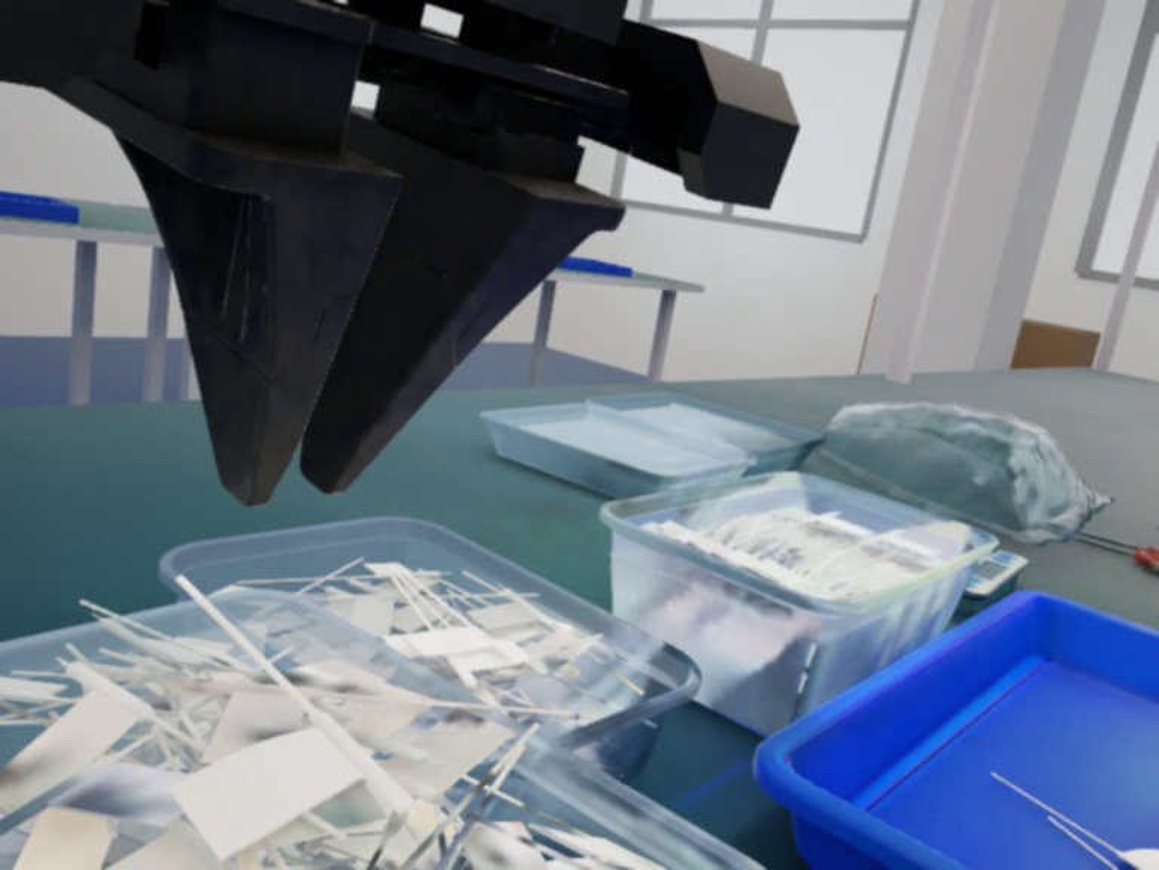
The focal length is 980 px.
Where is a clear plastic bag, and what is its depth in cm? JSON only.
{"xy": [990, 453], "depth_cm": 69.2}
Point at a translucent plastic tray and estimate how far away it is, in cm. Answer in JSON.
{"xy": [645, 458], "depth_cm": 71.7}
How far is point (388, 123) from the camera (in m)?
0.188
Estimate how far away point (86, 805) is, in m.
0.167
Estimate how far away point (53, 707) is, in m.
0.229
